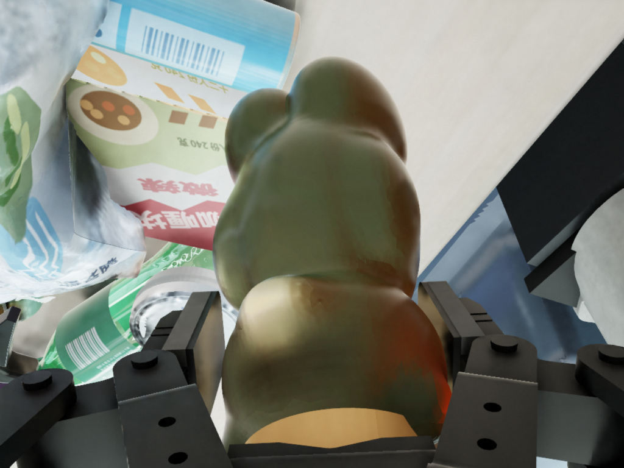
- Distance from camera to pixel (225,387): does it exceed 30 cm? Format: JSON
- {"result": false}
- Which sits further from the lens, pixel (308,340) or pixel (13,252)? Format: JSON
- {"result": "pixel (13,252)"}
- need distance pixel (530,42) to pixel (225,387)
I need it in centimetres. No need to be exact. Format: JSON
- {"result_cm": 25}
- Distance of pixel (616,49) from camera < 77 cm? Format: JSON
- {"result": true}
